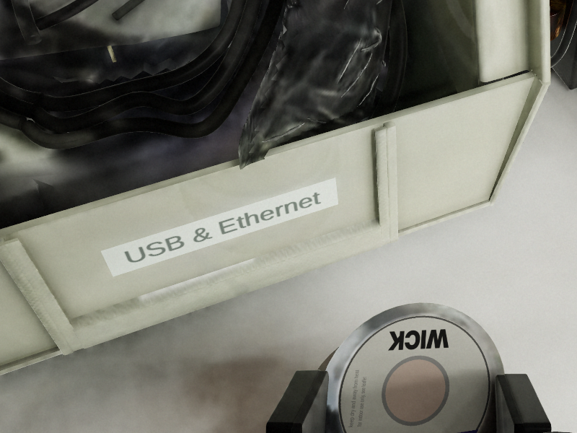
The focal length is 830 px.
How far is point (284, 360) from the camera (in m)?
0.288
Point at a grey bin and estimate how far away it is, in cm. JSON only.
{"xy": [471, 141], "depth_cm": 25.5}
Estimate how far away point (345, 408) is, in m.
0.187
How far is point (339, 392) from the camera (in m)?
0.189
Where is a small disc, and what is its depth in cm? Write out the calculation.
Position in the image: (427, 401)
Opposite edges: (327, 398), (495, 402)
Size in pixels = sqrt((495 - 327)^2 + (402 - 398)^2) = 168 px
True size ≈ 3.8 cm
Distance = focal length * true size / size in pixels = 830 * 3.8 / 168 = 18.8 cm
